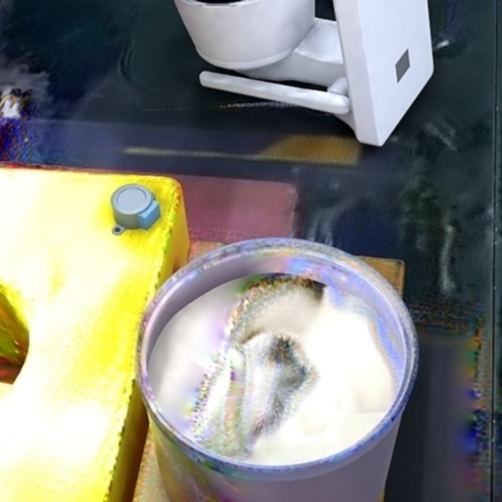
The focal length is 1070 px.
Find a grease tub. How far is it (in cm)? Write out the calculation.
Pixel: (299, 426)
Edge pixels: (135, 372), (417, 372)
Size in the image = 417 - 135 = 282 px
Physical size ≈ 12.7 cm
Distance = focal length · physical size / size in the image = 1070 · 12.7 / 282 = 48.2 cm
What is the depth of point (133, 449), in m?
0.588
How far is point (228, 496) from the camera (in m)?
0.476
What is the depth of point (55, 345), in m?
0.601
